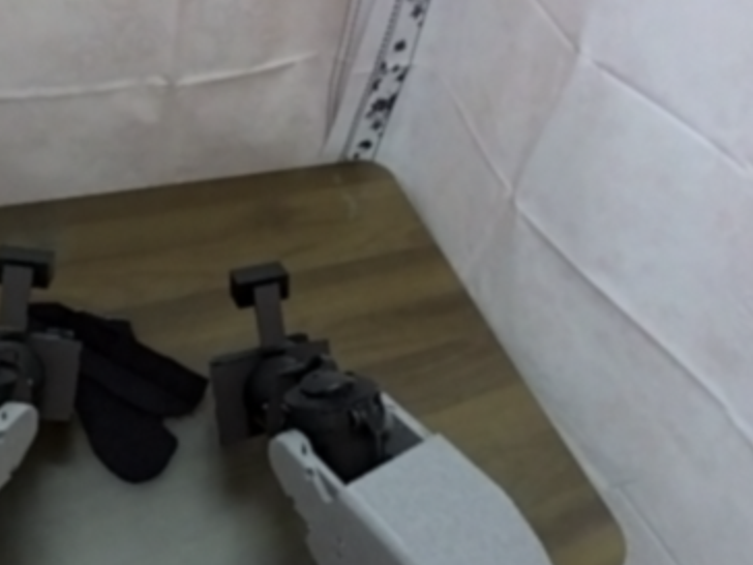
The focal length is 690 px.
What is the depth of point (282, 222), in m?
0.877
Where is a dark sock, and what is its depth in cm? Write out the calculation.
Position in the image: (139, 443)
Edges: (76, 413), (168, 463)
Apparent size = √((168 - 76)² + (463 - 413)²) = 105 px
True size ≈ 9.9 cm
Distance = focal length × true size / apparent size = 690 × 9.9 / 105 = 65.1 cm
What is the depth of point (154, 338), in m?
0.719
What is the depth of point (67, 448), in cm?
62.3
